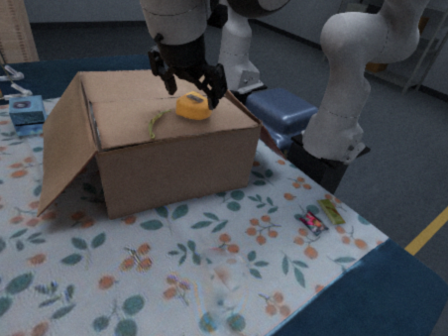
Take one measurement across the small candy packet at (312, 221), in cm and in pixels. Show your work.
Physical size ~ 5.4 cm
Endpoints: (304, 214), (322, 231)
Size in the image = sqrt((322 - 304)**2 + (231 - 214)**2) = 25 px
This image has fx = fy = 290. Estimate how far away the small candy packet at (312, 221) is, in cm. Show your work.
Distance = focal length * physical size / size in the image = 290 * 5.4 / 25 = 62.6 cm
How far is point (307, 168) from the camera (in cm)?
90.0
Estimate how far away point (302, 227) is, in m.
0.640
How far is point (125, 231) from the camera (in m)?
0.565
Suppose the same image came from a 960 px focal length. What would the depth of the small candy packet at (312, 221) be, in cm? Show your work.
Distance = focal length * physical size / size in the image = 960 * 5.4 / 25 = 207.4 cm
